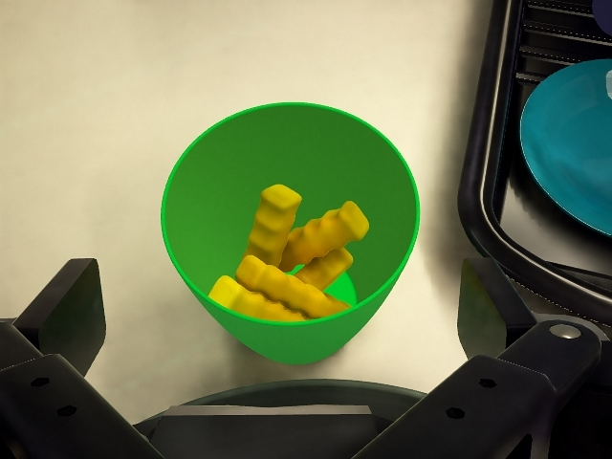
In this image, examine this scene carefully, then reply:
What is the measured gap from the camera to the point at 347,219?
0.777 feet

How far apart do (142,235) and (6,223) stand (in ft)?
0.198

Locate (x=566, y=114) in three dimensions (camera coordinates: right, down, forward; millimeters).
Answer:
(118, -52, 306)

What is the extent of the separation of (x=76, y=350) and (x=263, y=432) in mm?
64

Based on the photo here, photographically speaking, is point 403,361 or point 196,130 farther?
point 196,130

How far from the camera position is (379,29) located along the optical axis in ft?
1.127

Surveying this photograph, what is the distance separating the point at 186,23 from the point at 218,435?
0.291 m

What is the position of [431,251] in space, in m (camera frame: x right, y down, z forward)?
(0.053, 0.009, 0.282)

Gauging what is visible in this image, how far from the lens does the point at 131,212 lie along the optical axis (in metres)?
0.293

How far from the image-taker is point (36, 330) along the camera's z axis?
0.122 meters

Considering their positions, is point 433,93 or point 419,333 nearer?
point 419,333

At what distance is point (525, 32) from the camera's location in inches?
13.29

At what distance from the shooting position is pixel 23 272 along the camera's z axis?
0.280m

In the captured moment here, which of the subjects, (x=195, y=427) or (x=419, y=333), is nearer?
(x=195, y=427)

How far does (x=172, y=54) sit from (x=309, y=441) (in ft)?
0.921

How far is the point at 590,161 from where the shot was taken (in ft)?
0.970

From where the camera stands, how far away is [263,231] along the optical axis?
0.244 meters

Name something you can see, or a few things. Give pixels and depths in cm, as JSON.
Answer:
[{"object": "yellow toy fry", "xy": [311, 239], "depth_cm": 24.8}]
